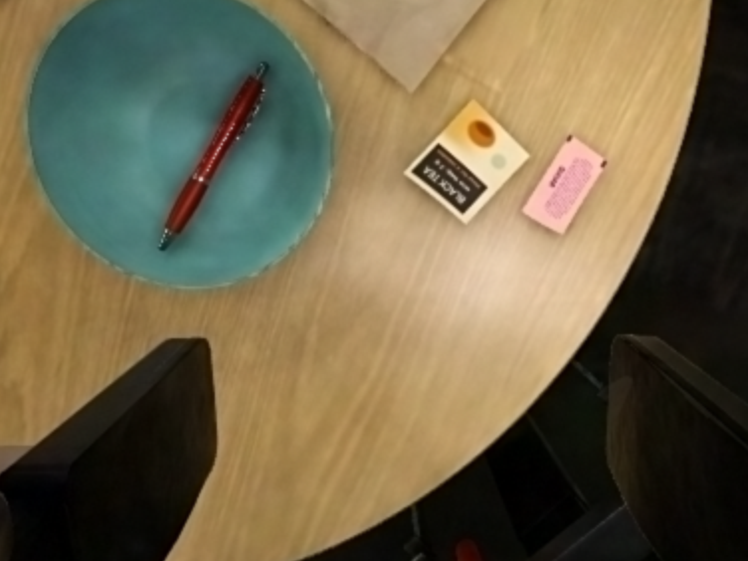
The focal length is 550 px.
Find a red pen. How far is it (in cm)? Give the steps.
Pixel: (195, 193)
Endpoints: (159, 249), (269, 65)
Apparent span = sqrt((269 - 159)^2 + (249 - 65)^2) = 214 px
Actual span ≈ 13.7 cm
Distance from the camera = focal length * actual span / apparent span = 550 * 13.7 / 214 = 35.2 cm
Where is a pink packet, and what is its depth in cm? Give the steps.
Pixel: (561, 199)
Endpoints: (541, 223), (588, 148)
Apparent span = sqrt((588 - 541)^2 + (223 - 148)^2) = 89 px
Actual span ≈ 6.2 cm
Distance from the camera = focal length * actual span / apparent span = 550 * 6.2 / 89 = 38.3 cm
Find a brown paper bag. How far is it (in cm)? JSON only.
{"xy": [406, 12], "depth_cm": 37.0}
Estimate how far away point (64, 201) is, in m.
0.326
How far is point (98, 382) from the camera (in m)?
0.407
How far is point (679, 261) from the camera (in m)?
1.163
